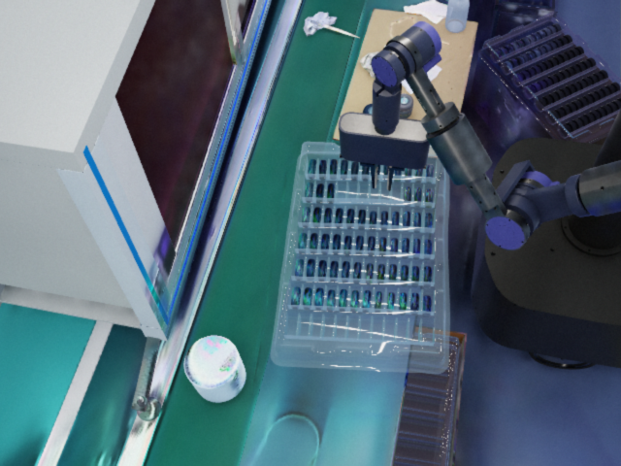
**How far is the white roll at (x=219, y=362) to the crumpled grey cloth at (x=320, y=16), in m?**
about 0.96 m

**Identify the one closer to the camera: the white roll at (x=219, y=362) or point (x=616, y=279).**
the white roll at (x=219, y=362)

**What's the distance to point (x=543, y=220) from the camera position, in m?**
about 1.19 m

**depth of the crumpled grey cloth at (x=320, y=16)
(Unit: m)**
about 1.76 m

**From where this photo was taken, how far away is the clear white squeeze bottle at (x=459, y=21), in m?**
about 1.67 m

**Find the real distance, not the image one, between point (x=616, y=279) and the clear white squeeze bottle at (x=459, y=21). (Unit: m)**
about 0.80 m

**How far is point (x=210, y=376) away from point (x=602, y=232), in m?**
about 1.13 m

